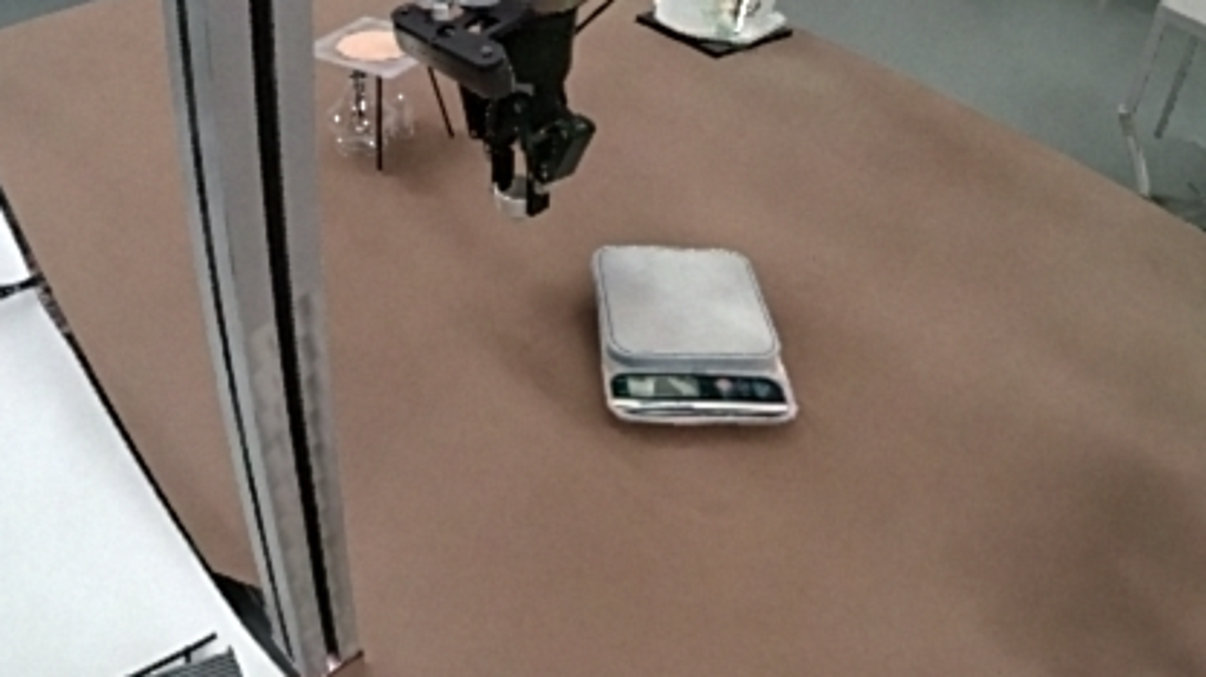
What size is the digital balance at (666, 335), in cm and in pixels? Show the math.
Real span ≈ 14.8 cm
Edge pixels: (601, 335), (777, 335)
Span in pixels = 777 - 601 = 176 px
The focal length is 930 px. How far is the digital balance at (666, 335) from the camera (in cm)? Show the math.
Depth = focal length · real span / span in pixels = 930 · 14.8 / 176 = 78.2 cm
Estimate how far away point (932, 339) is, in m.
0.822
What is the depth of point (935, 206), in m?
1.024
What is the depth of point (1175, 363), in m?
0.815
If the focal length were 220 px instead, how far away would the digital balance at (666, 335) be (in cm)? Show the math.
Depth = focal length · real span / span in pixels = 220 · 14.8 / 176 = 18.5 cm
